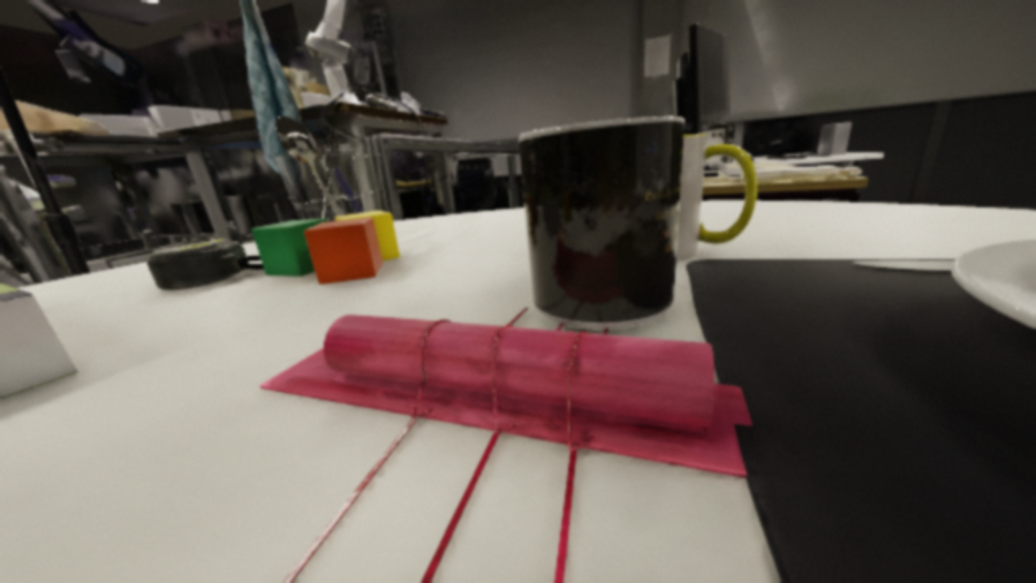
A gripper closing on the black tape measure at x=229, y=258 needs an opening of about 4.2 cm.
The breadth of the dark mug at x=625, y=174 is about 8.0 cm.
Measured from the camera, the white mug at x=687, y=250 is 30.3 cm away.
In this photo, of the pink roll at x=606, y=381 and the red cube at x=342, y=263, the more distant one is the red cube.
